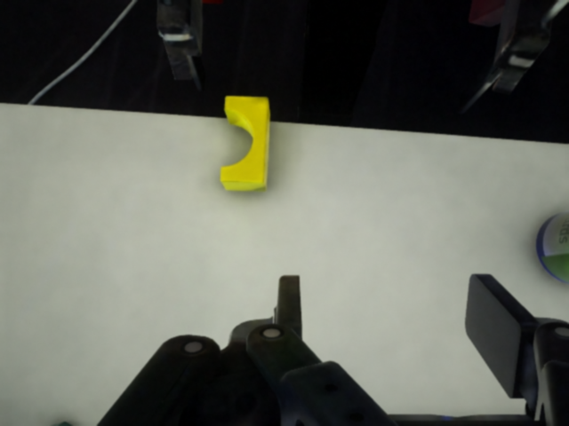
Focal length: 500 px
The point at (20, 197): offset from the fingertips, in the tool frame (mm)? The gripper should go 226 millimetres to the left, 15 millimetres down and 195 millimetres forward.
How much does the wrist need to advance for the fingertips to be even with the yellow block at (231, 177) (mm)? About 169 millimetres.
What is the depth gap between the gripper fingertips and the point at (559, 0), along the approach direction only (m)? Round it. Approximately 0.11 metres.
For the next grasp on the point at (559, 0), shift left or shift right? Right, no doubt.
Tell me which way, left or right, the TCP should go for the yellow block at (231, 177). Left, as far as I can tell.
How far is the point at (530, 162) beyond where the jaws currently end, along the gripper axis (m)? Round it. 0.20 metres more.
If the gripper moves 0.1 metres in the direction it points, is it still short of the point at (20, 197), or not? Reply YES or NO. YES
